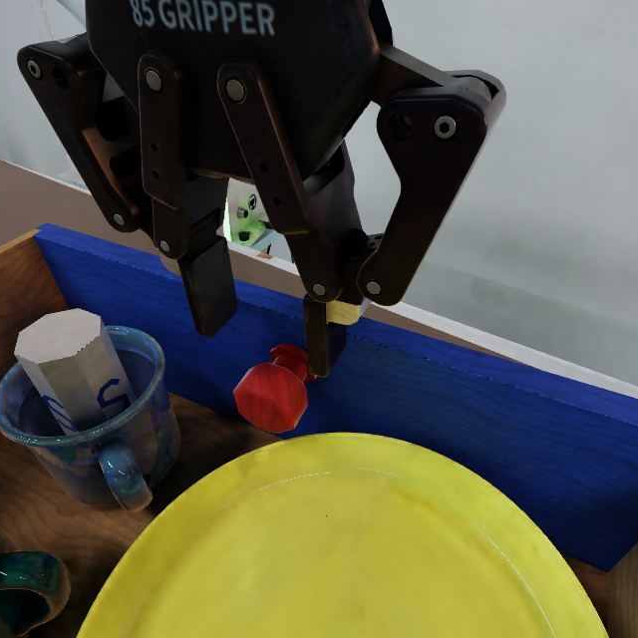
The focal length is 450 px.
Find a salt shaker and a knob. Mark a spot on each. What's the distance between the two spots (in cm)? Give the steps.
Salt shaker: pixel (77, 344), depth ~ 19.9 cm
Knob: pixel (272, 398), depth ~ 19.3 cm
Difference across the image ~ 8.9 cm
Depth difference = 19.9 - 19.3 = 0.6 cm
Distance = sqrt(difference across the image**2 + depth difference**2) = sqrt(8.9**2 + 0.6**2) = 8.9 cm
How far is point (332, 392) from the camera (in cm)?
22.9
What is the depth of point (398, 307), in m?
0.389
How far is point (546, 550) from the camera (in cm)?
18.1
